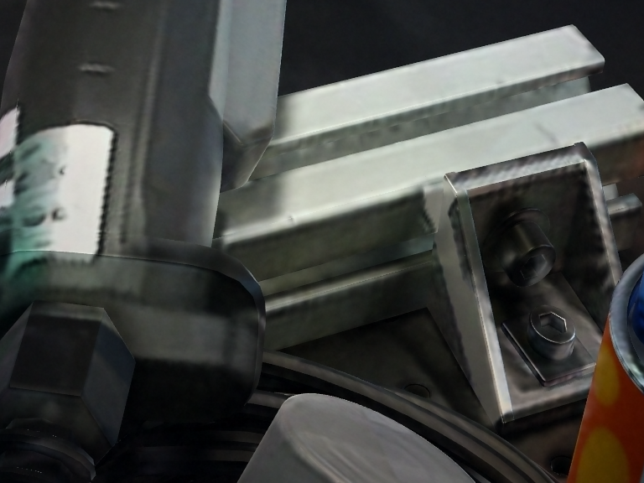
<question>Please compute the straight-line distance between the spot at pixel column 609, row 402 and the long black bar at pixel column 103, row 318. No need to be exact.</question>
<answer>11 cm</answer>
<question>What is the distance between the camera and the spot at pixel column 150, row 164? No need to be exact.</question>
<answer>52 cm</answer>
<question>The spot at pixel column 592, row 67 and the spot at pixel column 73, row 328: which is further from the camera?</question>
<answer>the spot at pixel column 592, row 67</answer>
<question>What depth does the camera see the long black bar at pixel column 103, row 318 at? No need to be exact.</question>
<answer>49 cm</answer>
